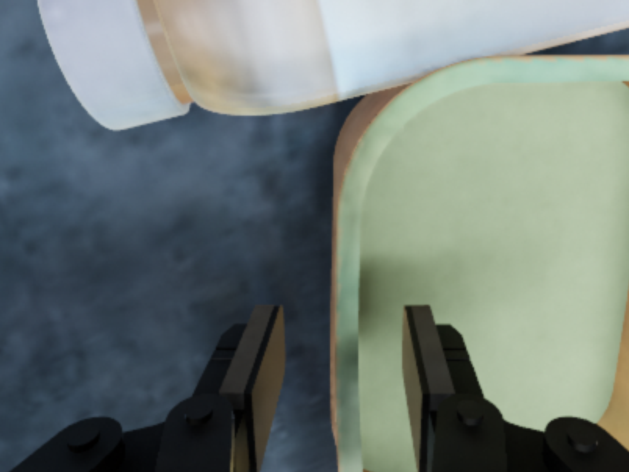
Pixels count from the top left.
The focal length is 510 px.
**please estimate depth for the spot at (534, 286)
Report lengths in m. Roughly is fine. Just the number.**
0.18

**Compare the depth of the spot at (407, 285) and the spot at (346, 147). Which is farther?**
spot at (407, 285)

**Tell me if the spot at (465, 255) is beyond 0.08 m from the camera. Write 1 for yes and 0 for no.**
1

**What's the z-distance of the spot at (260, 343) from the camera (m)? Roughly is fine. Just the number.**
0.12

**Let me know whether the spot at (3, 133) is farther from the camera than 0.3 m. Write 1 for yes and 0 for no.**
0

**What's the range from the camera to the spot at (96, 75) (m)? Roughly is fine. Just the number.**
0.10

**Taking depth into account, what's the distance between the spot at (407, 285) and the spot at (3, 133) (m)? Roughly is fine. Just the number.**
0.13

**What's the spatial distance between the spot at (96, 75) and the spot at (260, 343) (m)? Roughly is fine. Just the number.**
0.07

